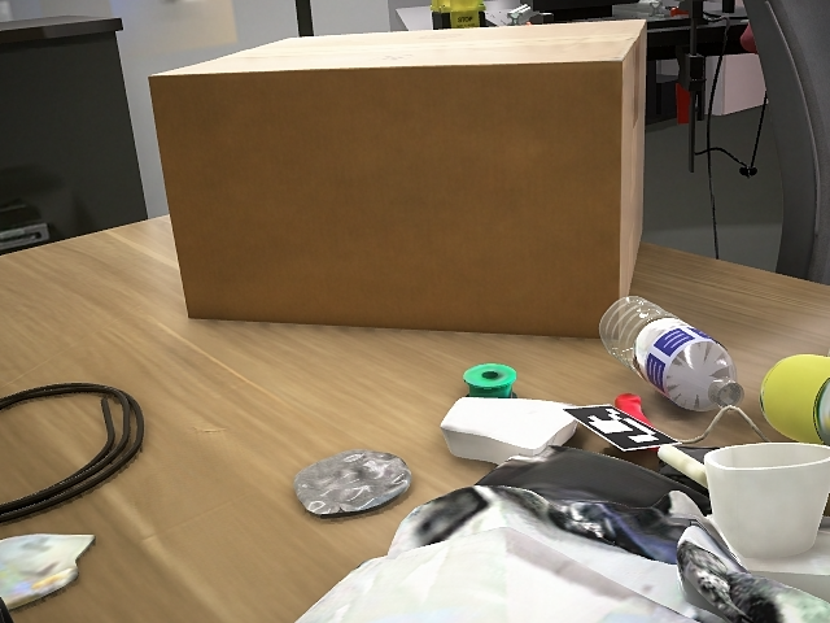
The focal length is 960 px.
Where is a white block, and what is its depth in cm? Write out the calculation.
Position in the image: (525, 421)
Edges: (441, 429), (574, 433)
Apparent size = √((574 − 441)² + (433 − 429)²) = 133 px
Real size ≈ 10.5 cm
Distance = focal length × real size ÷ apparent size = 960 × 10.5 ÷ 133 = 75.8 cm
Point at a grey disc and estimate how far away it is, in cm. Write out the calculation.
Position in the image: (370, 471)
Edges: (299, 500), (407, 465)
Apparent size = √((407 − 299)² + (500 − 465)²) = 114 px
Real size ≈ 8.5 cm
Distance = focal length × real size ÷ apparent size = 960 × 8.5 ÷ 114 = 71.6 cm
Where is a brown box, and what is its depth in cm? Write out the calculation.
Position in the image: (446, 239)
Edges: (167, 201), (643, 177)
Apparent size = √((643 − 167)² + (201 − 177)²) = 477 px
Real size ≈ 48.5 cm
Distance = focal length × real size ÷ apparent size = 960 × 48.5 ÷ 477 = 97.6 cm
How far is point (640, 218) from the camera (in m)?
1.163
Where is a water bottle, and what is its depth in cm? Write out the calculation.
Position in the image: (640, 338)
Edges: (644, 381), (688, 325)
Apparent size = √((688 − 644)² + (381 − 325)²) = 71 px
Real size ≈ 5.7 cm
Distance = focal length × real size ÷ apparent size = 960 × 5.7 ÷ 71 = 77.1 cm
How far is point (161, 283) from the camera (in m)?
1.173
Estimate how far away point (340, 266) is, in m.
0.972
